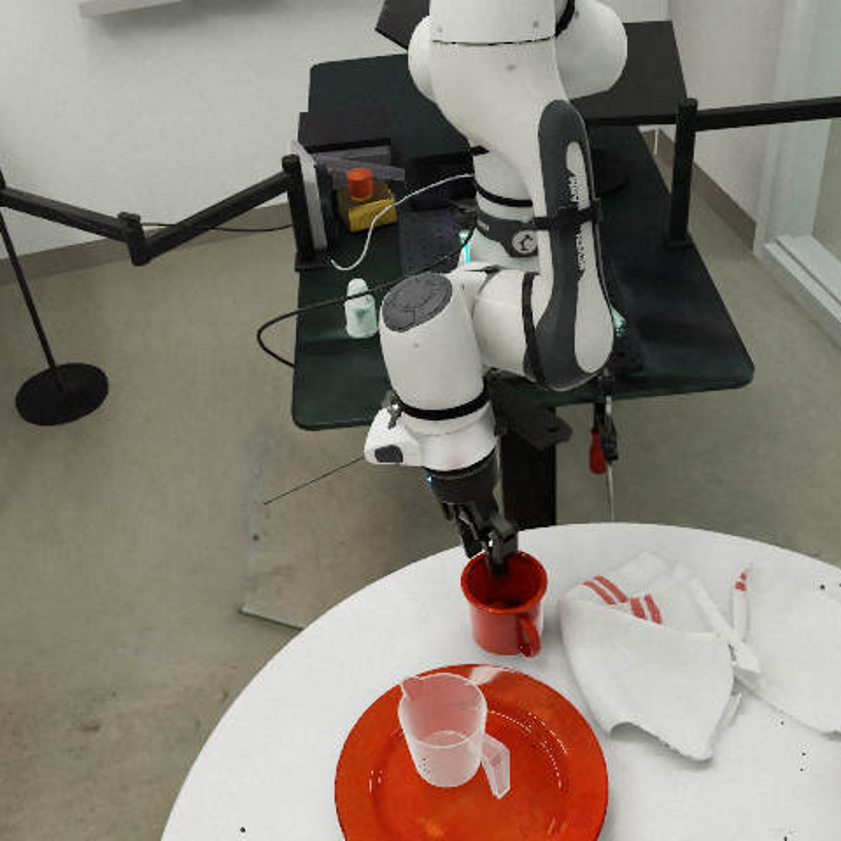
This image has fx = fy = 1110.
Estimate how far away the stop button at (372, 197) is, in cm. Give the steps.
True size: about 8.9 cm
Edge pixels: (338, 205), (392, 193)
Apparent size = sqrt((392 - 338)^2 + (205 - 193)^2) = 55 px
Depth = focal length * true size / apparent size = 1110 * 8.9 / 55 = 179.6 cm
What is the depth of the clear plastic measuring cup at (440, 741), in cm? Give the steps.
True size: about 7.6 cm
Edge pixels: (410, 752), (485, 726)
Apparent size = sqrt((485 - 410)^2 + (752 - 726)^2) = 79 px
Depth = focal length * true size / apparent size = 1110 * 7.6 / 79 = 106.8 cm
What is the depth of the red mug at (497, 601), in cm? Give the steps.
True size: about 8.2 cm
Edge pixels: (466, 598), (542, 606)
Apparent size = sqrt((542 - 466)^2 + (606 - 598)^2) = 76 px
Depth = focal length * true size / apparent size = 1110 * 8.2 / 76 = 119.8 cm
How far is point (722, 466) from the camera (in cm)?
244.4
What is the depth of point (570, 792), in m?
1.043
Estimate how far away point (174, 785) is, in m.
1.956
